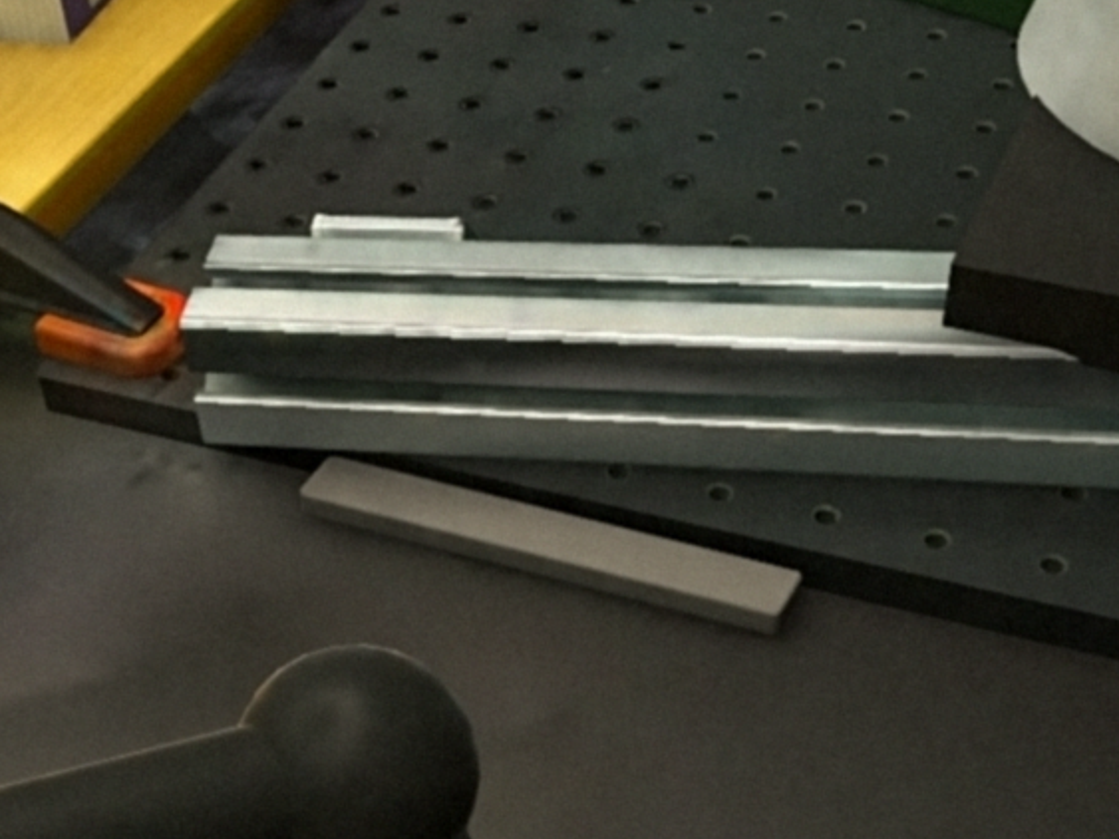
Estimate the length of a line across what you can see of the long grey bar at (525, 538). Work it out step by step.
Physical size ≈ 12.5 cm
Endpoints: (306, 483), (794, 606)
Size in pixels = √((794 − 306)² + (606 − 483)²) = 503 px
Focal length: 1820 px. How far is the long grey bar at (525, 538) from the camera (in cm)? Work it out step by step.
Distance from the camera = focal length × physical size ÷ size in pixels = 1820 × 12.5 ÷ 503 = 45.2 cm
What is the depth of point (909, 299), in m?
0.43
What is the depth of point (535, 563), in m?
0.44
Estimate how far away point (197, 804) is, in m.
0.24
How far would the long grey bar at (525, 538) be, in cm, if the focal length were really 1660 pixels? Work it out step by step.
Distance from the camera = focal length × physical size ÷ size in pixels = 1660 × 12.5 ÷ 503 = 41.3 cm
